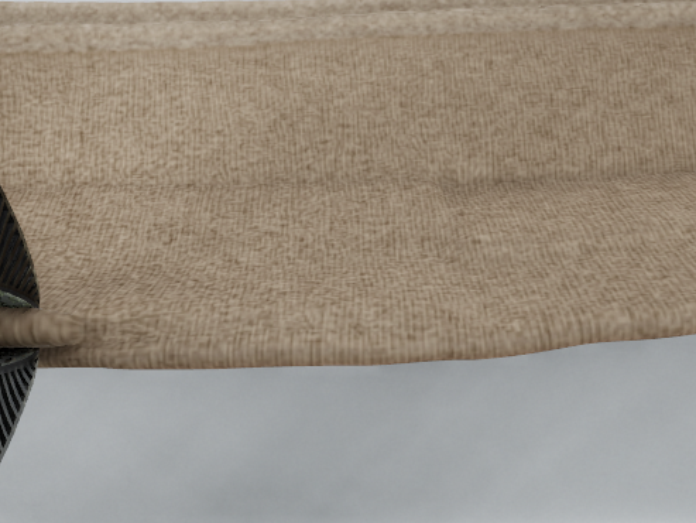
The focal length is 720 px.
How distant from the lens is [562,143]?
0.861ft

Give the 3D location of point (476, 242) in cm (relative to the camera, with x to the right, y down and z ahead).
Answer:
(4.1, -0.6, 22.7)

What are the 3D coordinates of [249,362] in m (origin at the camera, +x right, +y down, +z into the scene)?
(-0.027, 0.027, 0.194)

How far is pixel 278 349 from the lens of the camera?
0.19m

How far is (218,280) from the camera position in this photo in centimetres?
21.8

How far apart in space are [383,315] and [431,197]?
2.62 inches

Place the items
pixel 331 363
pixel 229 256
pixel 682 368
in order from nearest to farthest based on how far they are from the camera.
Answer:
pixel 331 363, pixel 229 256, pixel 682 368

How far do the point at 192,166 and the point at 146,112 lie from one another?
0.092 feet

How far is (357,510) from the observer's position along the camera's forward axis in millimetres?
244

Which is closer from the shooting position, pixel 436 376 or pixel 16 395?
pixel 16 395

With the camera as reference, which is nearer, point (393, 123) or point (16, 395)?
point (16, 395)

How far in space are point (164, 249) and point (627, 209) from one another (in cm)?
15.2

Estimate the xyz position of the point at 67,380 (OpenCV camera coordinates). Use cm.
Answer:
(-10.1, 4.3, 25.7)

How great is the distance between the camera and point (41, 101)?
268mm

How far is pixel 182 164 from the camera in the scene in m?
0.26

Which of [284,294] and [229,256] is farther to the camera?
[229,256]

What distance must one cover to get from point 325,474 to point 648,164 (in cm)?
15.9

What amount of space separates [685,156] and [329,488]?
6.81 inches

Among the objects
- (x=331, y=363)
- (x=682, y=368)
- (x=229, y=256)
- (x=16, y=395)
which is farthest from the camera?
(x=682, y=368)

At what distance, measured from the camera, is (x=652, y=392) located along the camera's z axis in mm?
250

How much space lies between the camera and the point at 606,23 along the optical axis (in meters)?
0.27

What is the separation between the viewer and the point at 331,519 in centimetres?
24.4

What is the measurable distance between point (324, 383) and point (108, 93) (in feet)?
0.44
